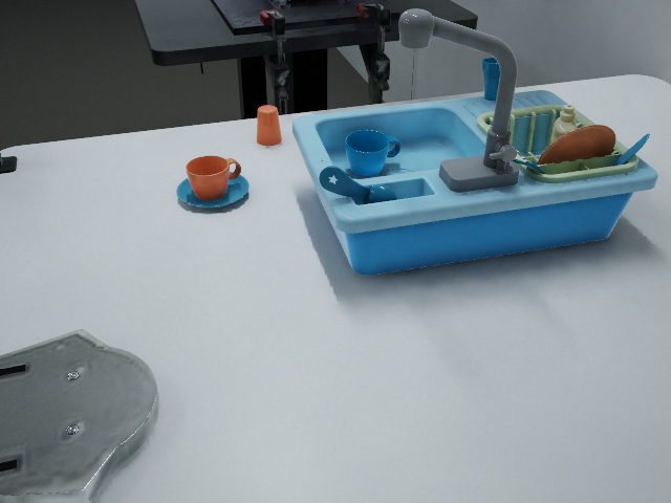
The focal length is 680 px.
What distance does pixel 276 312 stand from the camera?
73.9 centimetres

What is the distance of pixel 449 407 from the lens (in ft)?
2.071

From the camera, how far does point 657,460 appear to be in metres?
0.584

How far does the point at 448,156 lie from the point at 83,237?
495 mm

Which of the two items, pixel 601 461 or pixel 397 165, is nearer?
pixel 601 461

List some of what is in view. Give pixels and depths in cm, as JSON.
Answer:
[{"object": "blue utensil", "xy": [347, 190], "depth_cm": 73.8}, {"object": "grey toy faucet", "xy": [484, 168], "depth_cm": 77.0}, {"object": "blue saucer", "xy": [189, 197], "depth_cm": 93.1}, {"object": "blue mug", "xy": [368, 147], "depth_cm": 92.9}, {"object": "orange mug", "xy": [200, 169], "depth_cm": 94.3}]

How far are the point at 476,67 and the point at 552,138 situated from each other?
4.115ft

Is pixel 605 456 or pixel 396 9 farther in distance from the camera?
pixel 396 9

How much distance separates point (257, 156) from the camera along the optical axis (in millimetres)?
1038

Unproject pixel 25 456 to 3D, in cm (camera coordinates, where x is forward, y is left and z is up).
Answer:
(55.7, 25.4, -16.8)

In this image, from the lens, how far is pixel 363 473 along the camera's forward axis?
1.874ft

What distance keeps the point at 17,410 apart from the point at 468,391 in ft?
1.339

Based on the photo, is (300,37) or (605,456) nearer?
(605,456)

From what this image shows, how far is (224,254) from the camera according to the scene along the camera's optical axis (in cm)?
82.9

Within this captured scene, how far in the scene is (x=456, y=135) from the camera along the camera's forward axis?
941 millimetres

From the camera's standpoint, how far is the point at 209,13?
1274 mm

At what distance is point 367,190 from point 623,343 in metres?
0.312

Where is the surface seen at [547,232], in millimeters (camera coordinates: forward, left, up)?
(818, -255, 23)
